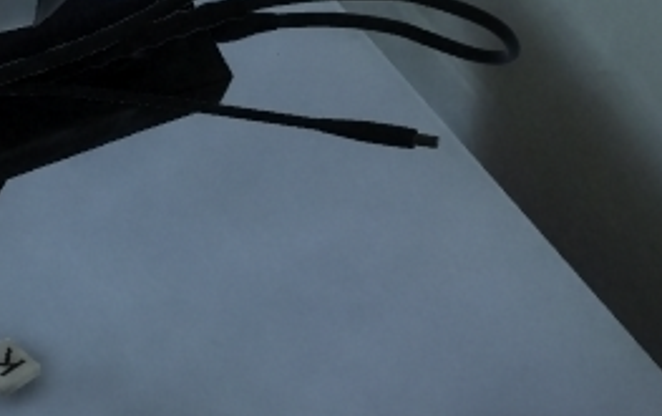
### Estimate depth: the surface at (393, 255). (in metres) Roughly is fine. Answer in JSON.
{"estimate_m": 1.4}

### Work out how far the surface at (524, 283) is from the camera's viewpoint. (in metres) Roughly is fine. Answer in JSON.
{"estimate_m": 1.4}

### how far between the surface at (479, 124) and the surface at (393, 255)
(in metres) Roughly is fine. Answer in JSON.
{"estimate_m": 0.2}

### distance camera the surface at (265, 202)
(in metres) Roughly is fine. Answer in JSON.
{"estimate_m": 1.5}

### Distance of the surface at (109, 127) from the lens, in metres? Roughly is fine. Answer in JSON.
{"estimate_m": 1.2}

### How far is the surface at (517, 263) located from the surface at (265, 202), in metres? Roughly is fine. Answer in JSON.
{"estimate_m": 0.1}

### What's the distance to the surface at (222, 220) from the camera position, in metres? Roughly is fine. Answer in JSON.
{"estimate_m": 1.4}

